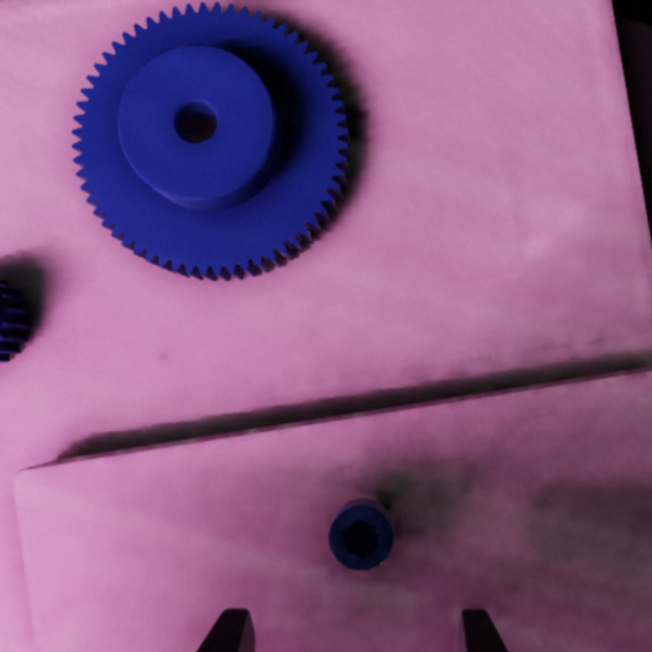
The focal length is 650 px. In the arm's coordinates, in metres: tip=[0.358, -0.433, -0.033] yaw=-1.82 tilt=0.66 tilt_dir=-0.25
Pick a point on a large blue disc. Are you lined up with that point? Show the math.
Large blue disc: at (253, 166)
Going straight down, the gripper lands at: (363, 567)
Offset right in the image ≈ -0.023 m
Offset up in the image ≈ 0.086 m
Image right, in the arm's axes = (cos(yaw), sin(yaw)) = (cos(-1.82), sin(-1.82)) = (-0.247, -0.969)
Image up, in the arm's axes = (-sin(yaw), cos(yaw)) = (0.969, -0.247)
Move = offset right * image right + offset up * image up = -0.023 * (-0.247, -0.969) + 0.086 * (0.969, -0.247) = (0.089, 0.001) m
New position = tip + move = (0.358, -0.433) + (0.089, 0.001) = (0.447, -0.432) m
Length of the move = sqrt(0.089^2 + 0.001^2) = 0.089 m
Lined up (within 0.02 m)? 0.089 >= 0.02, so no
